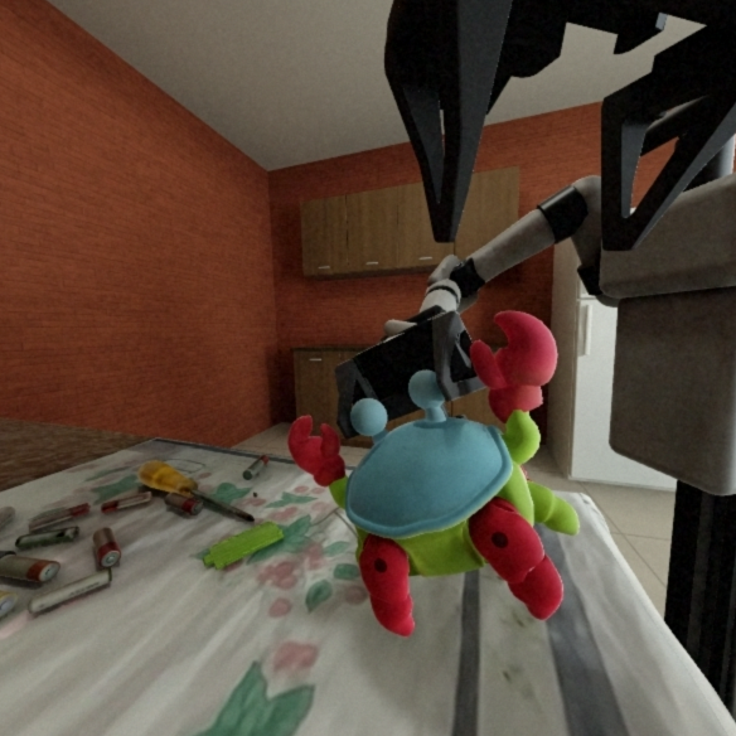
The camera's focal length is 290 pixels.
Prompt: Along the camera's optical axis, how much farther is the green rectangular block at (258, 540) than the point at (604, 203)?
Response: About 14.4 cm.

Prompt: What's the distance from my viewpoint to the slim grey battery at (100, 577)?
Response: About 24.4 cm.

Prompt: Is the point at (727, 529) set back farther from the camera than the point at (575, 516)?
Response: Yes.

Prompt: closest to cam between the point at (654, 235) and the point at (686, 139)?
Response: The point at (686, 139).

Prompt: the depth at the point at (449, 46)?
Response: About 7.8 cm.

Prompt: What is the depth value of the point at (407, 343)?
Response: About 24.4 cm.

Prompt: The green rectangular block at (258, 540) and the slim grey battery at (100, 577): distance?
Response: About 11.4 cm.

